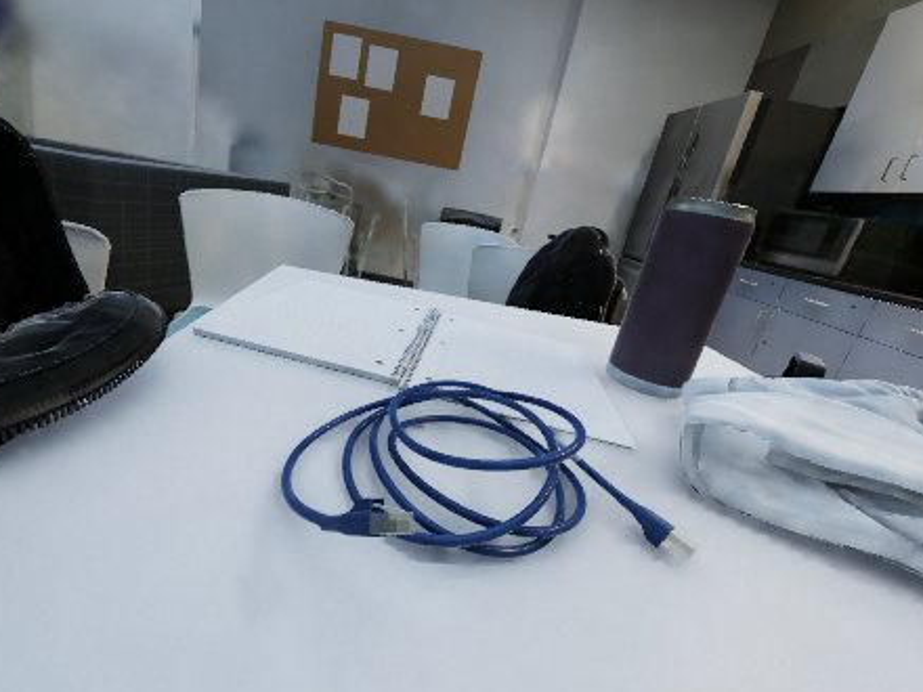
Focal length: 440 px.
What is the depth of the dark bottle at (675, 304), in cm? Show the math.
Actual size ≈ 20.8 cm
Edges: (642, 393), (714, 201)
Size in pixels = √((714 - 642)² + (393 - 201)²) = 205 px
Distance from the camera = focal length × actual size / size in pixels = 440 × 20.8 / 205 = 44.6 cm
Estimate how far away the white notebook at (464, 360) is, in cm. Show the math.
Actual size ≈ 40.7 cm
Edges: (247, 304), (608, 398)
Size in pixels = √((608 - 247)² + (398 - 304)²) = 373 px
Distance from the camera = focal length × actual size / size in pixels = 440 × 40.7 / 373 = 48.0 cm
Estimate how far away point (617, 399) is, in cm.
46.1
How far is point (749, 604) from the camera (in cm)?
22.7
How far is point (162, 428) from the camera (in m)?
0.274
